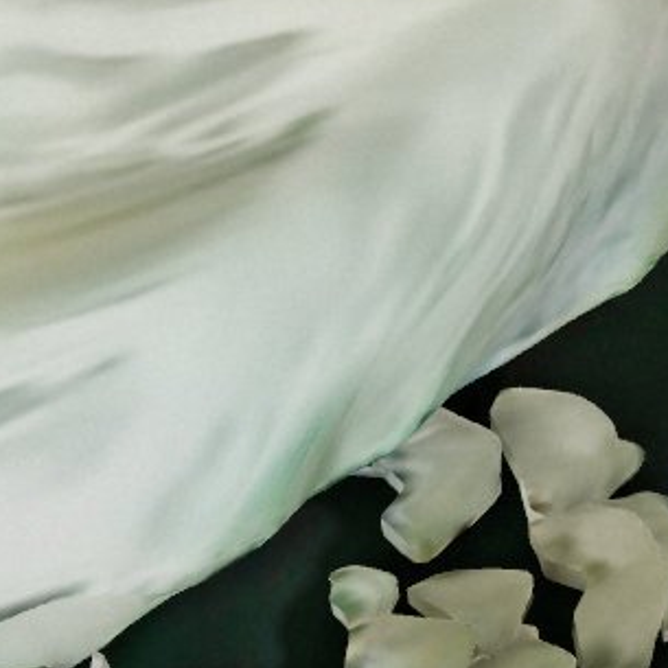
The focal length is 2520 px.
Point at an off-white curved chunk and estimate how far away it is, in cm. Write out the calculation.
Position in the image: (563, 471)
Endpoints: (508, 463), (610, 422)
Span in pixels = √((610 - 508)² + (463 - 422)²) = 110 px
Real span ≈ 2.2 cm
Depth = focal length · real span / span in pixels = 2520 · 2.2 / 110 = 50.4 cm
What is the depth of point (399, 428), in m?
0.464
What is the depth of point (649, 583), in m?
0.472
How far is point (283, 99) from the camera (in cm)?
47.8
